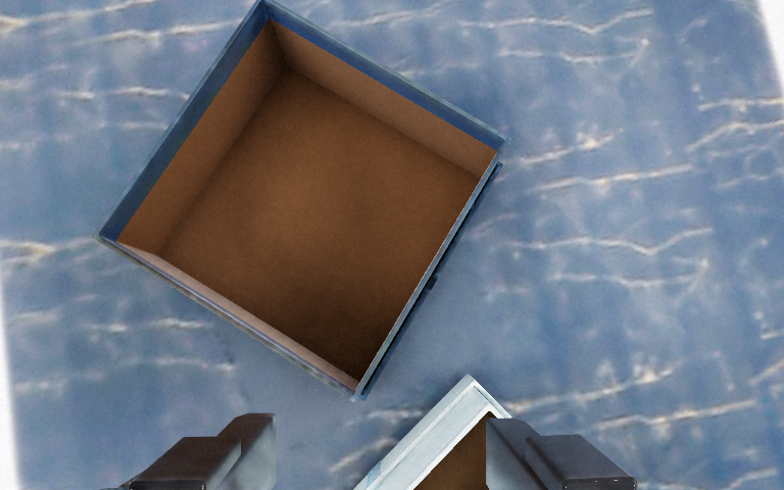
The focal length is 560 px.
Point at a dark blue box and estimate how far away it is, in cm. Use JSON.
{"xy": [278, 216], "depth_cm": 33.2}
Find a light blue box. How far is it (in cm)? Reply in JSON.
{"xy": [420, 433], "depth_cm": 30.1}
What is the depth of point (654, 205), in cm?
35.0
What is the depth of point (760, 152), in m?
0.357
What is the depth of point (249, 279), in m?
0.326
